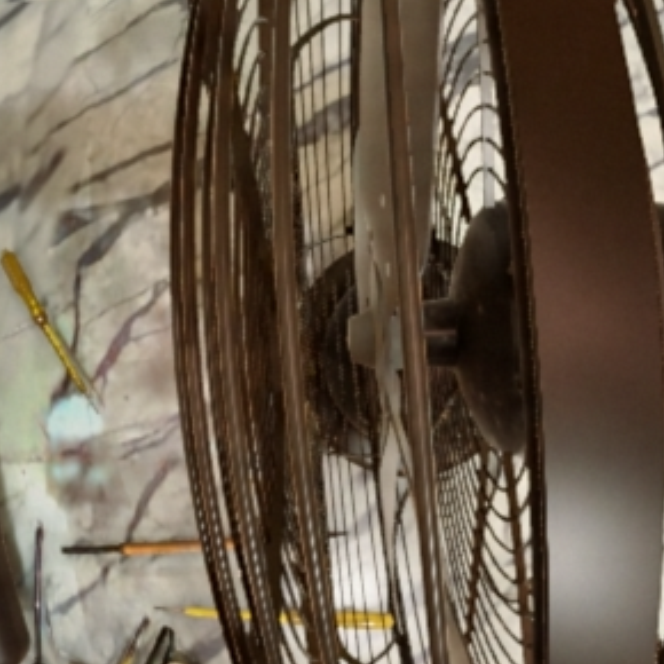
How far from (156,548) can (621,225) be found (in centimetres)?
58.7

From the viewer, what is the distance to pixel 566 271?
41 millimetres

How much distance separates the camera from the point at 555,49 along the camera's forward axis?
0.042 m

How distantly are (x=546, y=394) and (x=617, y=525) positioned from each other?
1.1 cm

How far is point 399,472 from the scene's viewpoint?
23.08 inches

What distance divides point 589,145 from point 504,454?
22.3 cm

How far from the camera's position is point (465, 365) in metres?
0.254

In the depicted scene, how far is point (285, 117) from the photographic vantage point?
0.204 feet

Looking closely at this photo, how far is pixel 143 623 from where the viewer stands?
55.7 cm

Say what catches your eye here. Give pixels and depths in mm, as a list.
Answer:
- black wire fan cage (280, 516): 167 mm
- black table fan (639, 360): 40 mm

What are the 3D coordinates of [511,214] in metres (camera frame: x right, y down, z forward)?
(0.015, -0.010, 0.053)

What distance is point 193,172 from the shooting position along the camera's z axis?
8.1 centimetres

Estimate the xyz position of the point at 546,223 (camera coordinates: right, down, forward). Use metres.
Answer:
(0.014, -0.007, 0.041)

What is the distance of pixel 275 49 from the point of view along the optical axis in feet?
0.209

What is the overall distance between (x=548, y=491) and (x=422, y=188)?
0.511 feet
